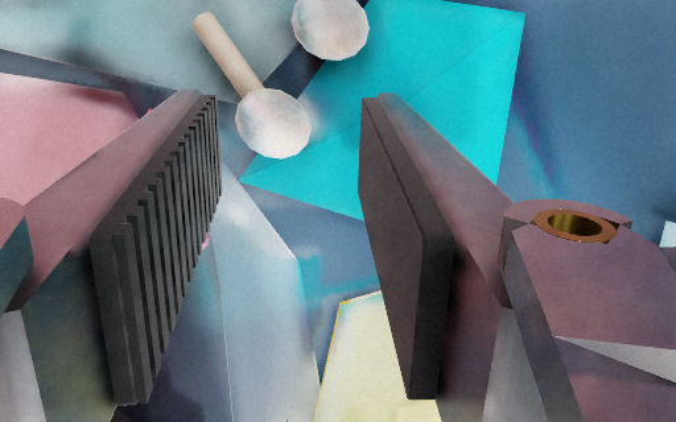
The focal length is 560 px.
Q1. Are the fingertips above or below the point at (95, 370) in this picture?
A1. above

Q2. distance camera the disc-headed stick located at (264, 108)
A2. around 5.0 inches

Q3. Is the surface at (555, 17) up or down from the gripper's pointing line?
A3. up

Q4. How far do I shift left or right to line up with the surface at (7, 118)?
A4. left 2.4 inches

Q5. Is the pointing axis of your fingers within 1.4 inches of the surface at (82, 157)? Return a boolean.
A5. false

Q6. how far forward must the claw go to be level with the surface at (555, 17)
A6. around 1.2 inches

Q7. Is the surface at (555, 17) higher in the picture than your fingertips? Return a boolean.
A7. true

